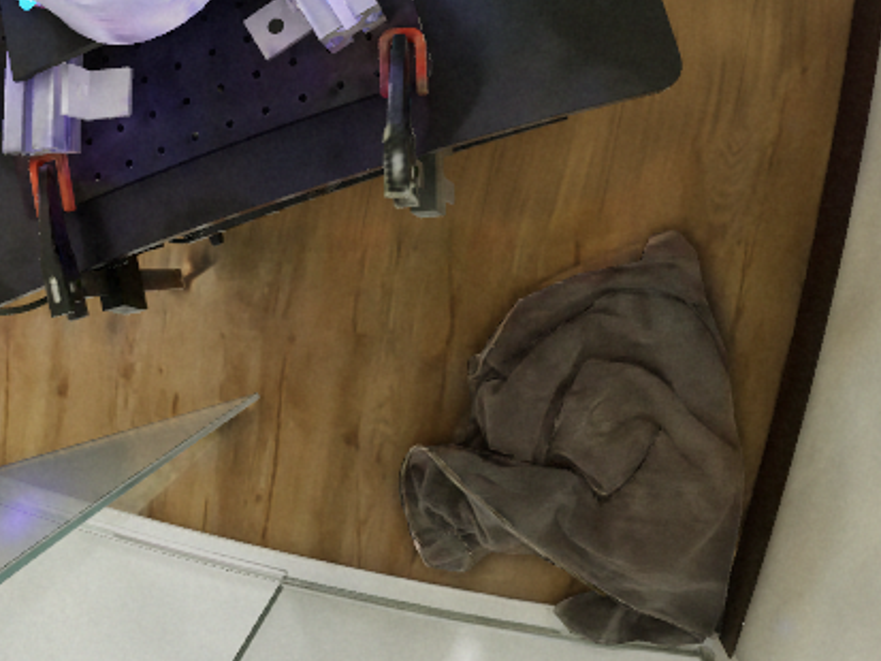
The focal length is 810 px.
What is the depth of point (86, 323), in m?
1.24
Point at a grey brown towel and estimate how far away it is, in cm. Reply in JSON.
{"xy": [557, 446], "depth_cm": 119.4}
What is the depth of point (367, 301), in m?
1.25
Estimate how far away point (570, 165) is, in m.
1.23
